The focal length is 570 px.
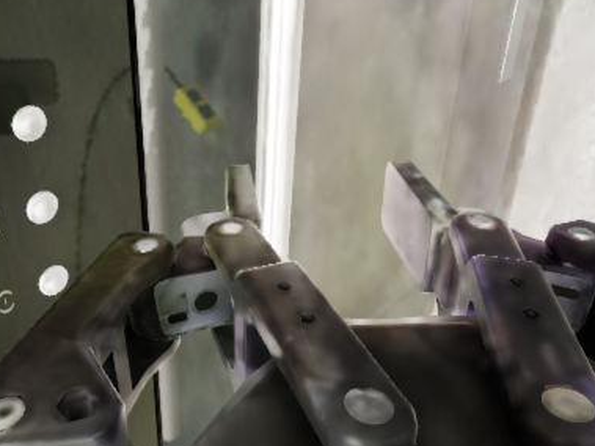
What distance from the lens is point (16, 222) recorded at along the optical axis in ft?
0.586

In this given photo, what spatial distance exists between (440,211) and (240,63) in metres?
0.134

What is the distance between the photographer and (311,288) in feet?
0.321

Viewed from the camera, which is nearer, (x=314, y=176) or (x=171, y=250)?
(x=171, y=250)

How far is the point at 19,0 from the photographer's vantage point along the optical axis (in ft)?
0.508

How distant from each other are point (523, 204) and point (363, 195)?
1.528 ft

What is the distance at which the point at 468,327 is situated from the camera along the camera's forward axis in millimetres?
104

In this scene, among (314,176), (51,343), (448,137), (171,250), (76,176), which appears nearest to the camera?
(51,343)

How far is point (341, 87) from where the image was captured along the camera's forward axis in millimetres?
315

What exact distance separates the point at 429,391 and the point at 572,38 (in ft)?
2.265

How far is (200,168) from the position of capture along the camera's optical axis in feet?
0.804

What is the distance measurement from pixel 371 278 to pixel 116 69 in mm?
285

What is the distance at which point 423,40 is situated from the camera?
37.5 centimetres

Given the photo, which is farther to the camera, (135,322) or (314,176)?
(314,176)

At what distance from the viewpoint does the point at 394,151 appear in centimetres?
39.5

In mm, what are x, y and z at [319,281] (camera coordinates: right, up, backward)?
(12, -37, -370)

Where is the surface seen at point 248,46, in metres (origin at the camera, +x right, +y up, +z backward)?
(-0.022, 0.077, -0.244)

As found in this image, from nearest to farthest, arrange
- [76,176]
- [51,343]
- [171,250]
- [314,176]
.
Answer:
1. [51,343]
2. [171,250]
3. [76,176]
4. [314,176]

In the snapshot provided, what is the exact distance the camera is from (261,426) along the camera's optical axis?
0.263 ft

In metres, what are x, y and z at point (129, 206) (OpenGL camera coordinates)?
(-0.066, 0.006, -0.217)

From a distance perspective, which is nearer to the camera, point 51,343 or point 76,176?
point 51,343

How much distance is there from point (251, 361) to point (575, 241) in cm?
7.1

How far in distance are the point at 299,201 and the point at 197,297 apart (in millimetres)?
203
